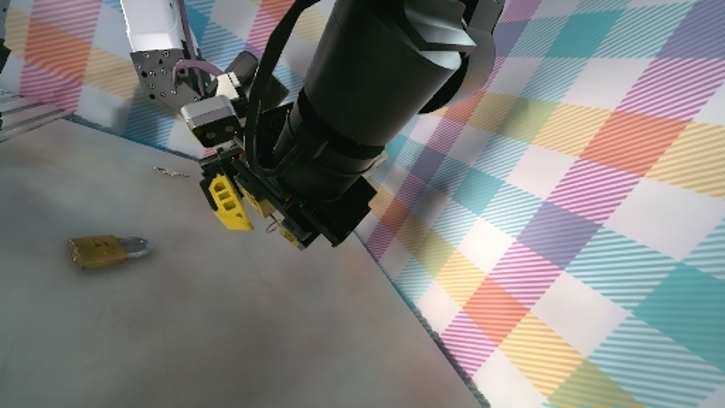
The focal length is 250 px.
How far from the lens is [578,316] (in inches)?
15.05

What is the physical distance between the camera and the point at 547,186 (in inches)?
18.25

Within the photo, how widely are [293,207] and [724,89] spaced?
22.36 inches

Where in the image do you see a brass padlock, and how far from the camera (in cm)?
(96, 257), 29.1 cm

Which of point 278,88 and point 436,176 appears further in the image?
point 436,176

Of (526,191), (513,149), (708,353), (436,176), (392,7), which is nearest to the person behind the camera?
(392,7)

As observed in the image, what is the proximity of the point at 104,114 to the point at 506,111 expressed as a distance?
94.7cm

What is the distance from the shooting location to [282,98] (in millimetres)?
350

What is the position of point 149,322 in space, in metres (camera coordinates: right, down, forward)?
(-0.229, 0.127, 0.273)

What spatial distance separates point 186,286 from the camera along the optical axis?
33.4 centimetres

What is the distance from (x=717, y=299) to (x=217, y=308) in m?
0.602

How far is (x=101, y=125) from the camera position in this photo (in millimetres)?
621

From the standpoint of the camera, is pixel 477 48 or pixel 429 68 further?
pixel 477 48

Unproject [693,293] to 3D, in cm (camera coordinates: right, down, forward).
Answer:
(40.3, 11.0, 30.9)

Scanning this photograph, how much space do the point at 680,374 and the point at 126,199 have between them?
0.807 metres

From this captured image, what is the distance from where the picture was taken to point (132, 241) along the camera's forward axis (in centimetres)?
35.4

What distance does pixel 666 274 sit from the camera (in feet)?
1.081

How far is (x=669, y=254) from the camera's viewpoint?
13.08 inches
